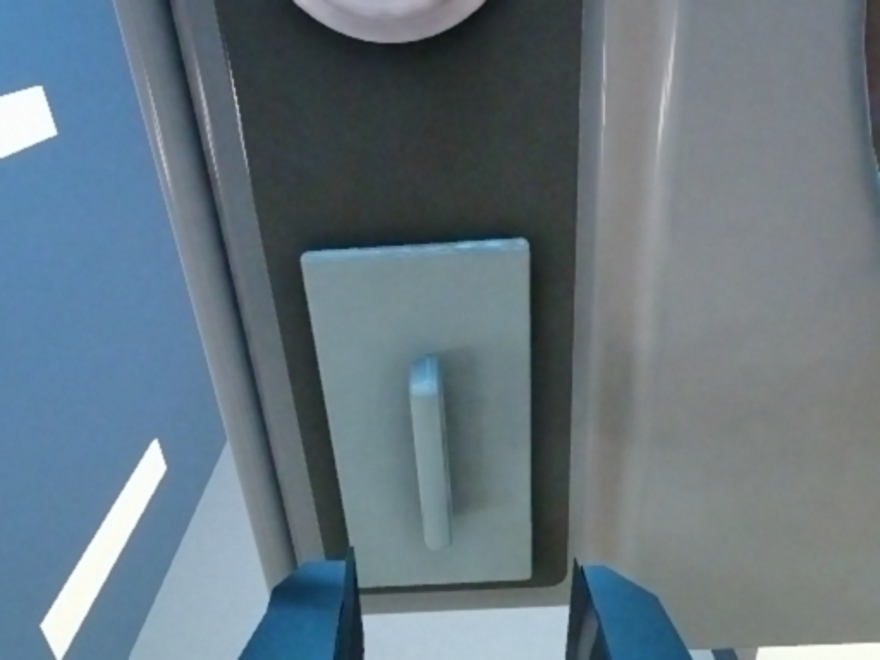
The washing machine soap drawer: how wide? Answer: 49 millimeters.
Say the depth of the washing machine soap drawer. Answer: 153 millimeters.
